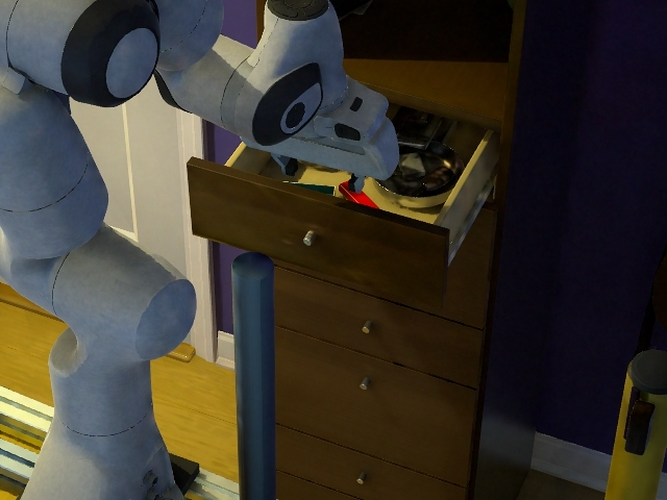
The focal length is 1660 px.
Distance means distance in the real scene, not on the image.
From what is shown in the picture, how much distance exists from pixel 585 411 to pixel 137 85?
5.651ft

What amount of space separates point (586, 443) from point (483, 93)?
3.560ft

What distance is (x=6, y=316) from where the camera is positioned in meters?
3.443

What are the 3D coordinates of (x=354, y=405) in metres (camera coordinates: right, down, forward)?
(0.034, 0.244, 2.607)

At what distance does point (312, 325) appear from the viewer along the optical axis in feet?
8.297

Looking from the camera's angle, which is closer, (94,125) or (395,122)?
(395,122)

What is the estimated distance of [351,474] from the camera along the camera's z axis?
2.721m

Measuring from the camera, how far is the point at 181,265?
3.217 meters

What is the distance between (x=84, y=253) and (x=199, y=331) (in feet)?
5.315

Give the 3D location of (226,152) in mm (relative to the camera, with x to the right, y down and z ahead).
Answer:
(-192, -175, 2983)

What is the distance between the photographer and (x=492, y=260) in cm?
230.8

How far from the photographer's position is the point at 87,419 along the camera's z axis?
1.822m

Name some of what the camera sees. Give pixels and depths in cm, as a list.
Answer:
- drawer (360, 327): 248.7 cm

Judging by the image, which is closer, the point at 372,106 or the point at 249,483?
the point at 249,483

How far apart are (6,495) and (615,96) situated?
3.694 feet

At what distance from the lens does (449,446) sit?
8.448ft

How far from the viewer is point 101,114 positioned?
3070mm

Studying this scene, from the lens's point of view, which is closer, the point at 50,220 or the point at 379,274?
the point at 50,220
